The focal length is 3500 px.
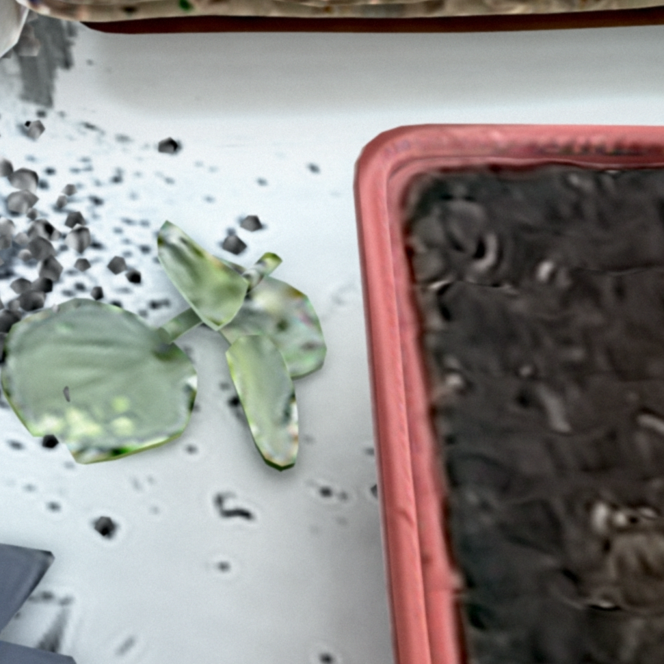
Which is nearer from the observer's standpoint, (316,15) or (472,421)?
(472,421)

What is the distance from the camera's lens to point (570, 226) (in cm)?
71.7

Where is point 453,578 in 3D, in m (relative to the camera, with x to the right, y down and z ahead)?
(0.023, 0.046, 0.654)

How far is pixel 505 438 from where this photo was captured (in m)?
0.67

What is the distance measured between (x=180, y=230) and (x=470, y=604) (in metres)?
0.17

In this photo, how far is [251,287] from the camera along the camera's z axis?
0.80 meters

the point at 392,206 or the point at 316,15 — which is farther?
the point at 316,15

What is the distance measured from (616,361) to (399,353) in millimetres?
44

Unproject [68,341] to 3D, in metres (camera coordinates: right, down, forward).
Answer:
(-0.059, 0.002, 0.783)

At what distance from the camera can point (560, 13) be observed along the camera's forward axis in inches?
33.45

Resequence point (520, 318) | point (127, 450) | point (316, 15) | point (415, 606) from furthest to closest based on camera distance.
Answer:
1. point (316, 15)
2. point (127, 450)
3. point (520, 318)
4. point (415, 606)

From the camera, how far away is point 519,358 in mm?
689

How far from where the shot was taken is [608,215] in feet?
2.36

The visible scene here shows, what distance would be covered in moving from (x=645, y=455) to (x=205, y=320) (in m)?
0.14

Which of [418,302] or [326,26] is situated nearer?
[418,302]

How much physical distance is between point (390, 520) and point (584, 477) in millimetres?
43

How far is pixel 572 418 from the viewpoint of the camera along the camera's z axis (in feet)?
2.24

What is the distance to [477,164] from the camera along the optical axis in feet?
2.37

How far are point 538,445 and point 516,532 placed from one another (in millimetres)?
21

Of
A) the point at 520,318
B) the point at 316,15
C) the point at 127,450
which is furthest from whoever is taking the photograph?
the point at 316,15

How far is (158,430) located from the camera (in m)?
0.77

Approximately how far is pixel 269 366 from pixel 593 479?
12.8 centimetres

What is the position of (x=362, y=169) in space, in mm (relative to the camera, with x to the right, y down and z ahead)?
(6, -33, 712)
